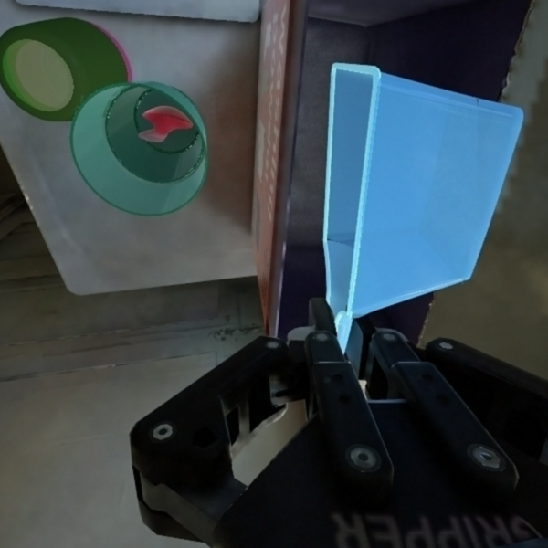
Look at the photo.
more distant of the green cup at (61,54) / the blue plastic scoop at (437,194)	green cup
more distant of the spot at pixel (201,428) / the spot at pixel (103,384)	spot at pixel (103,384)
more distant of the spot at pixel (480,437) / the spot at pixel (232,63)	spot at pixel (232,63)
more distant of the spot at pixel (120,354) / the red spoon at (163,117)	spot at pixel (120,354)
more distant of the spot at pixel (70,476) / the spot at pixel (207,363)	spot at pixel (207,363)
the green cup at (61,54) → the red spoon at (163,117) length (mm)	70
